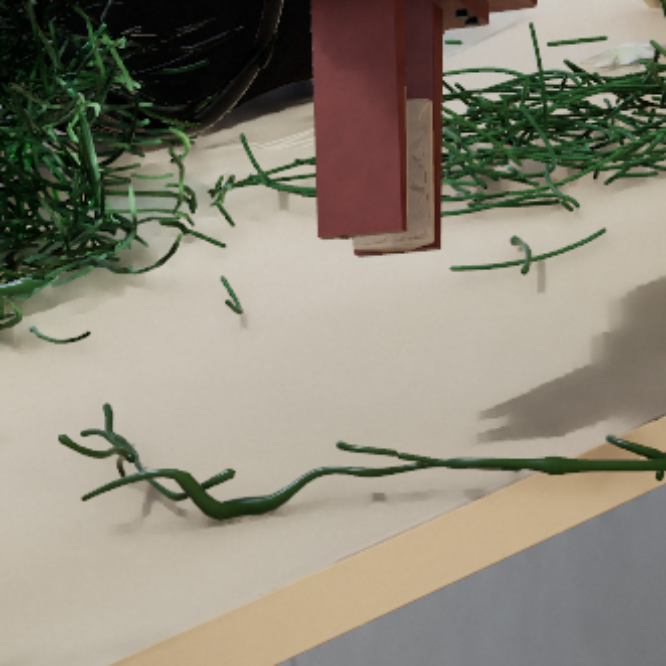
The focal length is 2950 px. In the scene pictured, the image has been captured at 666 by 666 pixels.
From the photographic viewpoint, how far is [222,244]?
1.04 m

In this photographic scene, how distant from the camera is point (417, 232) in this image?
77.1 centimetres

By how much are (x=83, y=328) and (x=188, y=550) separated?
24.7cm

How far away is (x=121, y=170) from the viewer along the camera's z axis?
1.18 metres

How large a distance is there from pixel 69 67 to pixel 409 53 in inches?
12.51

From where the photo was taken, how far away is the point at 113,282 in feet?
3.35

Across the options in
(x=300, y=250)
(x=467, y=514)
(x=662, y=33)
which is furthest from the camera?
(x=662, y=33)

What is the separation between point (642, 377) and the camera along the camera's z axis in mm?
802

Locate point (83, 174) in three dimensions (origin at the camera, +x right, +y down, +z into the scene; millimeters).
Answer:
(-91, -58, 1071)

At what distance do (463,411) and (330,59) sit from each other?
0.348 ft

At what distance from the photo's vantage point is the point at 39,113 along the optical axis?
3.436 feet

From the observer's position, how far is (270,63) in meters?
1.28

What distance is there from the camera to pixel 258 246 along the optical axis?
103.6 cm

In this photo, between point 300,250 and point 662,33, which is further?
point 662,33

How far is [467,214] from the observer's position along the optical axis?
1.02 m

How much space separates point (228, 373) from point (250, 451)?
8.4 cm

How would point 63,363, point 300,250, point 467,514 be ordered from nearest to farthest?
point 467,514
point 63,363
point 300,250

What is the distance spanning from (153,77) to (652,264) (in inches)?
14.93

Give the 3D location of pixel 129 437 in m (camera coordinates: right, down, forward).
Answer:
(-0.057, 0.030, 0.835)

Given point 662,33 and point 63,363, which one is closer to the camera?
point 63,363

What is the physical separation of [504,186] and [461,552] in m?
0.35

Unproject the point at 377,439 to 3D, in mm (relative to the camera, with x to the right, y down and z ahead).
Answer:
(12, 28, 790)
